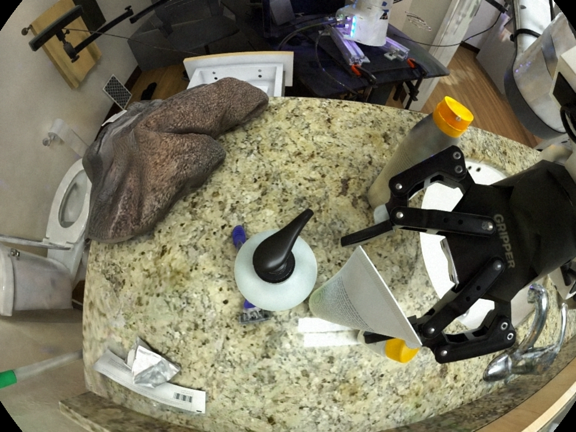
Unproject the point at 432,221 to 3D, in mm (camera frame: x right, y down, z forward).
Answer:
(87, 4, 124)

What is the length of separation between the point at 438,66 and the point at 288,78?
0.623 metres

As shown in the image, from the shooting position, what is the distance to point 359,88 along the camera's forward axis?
22.69 inches

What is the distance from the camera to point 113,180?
0.956 ft

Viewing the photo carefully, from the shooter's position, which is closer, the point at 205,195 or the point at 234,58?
the point at 205,195

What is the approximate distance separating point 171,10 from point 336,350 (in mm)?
1887

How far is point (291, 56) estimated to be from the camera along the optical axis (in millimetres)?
517

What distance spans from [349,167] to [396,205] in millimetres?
210

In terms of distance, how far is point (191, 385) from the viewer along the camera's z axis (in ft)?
0.768

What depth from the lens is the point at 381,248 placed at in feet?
0.990

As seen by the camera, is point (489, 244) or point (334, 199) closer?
point (489, 244)

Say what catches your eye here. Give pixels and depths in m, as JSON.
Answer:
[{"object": "white wrapper", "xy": [189, 395], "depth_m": 0.224}, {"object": "faucet", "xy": [540, 298], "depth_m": 0.196}, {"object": "crumpled silver wrapper", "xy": [144, 359], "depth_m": 0.220}, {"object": "razor", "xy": [251, 315], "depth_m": 0.259}, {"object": "grey brown towel", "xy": [125, 174], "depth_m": 0.280}, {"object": "office chair", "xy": [193, 33], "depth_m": 1.090}]

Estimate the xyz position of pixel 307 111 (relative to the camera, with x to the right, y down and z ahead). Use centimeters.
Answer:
(3.4, -18.2, 38.2)

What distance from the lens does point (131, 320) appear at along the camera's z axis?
259 mm

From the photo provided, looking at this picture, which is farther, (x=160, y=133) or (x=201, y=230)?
(x=201, y=230)

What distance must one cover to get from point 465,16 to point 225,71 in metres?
1.348

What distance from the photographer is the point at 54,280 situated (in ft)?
1.719

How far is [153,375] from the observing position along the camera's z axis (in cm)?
21.6
